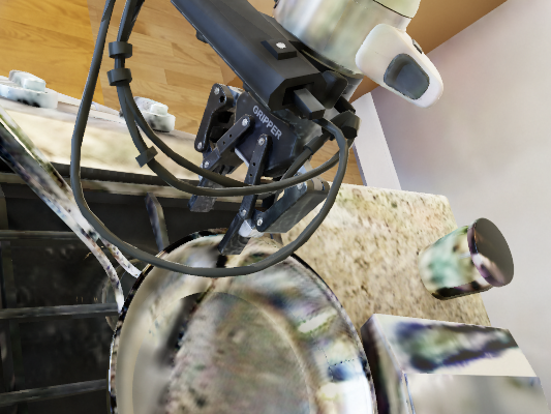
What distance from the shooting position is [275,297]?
613 mm

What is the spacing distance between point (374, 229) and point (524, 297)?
1391 millimetres

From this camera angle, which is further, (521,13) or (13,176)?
(521,13)

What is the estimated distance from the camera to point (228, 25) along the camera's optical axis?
39.6cm

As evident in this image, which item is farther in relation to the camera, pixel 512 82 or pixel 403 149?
pixel 403 149

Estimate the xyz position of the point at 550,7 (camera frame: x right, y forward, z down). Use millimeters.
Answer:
(853, 2040, -618)

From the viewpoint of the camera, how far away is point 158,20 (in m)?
2.127

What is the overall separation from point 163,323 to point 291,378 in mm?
140

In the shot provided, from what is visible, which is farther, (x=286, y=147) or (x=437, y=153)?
(x=437, y=153)

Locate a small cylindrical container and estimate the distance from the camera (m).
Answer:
(483,263), 0.803 m

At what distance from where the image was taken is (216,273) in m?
0.323

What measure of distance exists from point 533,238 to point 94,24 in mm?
1491

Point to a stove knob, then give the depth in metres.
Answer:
(16,85), 0.553 metres

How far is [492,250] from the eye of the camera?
0.829m

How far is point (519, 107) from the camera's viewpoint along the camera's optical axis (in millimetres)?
2095

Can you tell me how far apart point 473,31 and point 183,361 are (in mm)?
1991

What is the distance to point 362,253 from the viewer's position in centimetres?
80.7

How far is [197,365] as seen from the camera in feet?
1.746

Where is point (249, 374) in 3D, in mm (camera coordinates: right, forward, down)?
(-23, 565, 145)
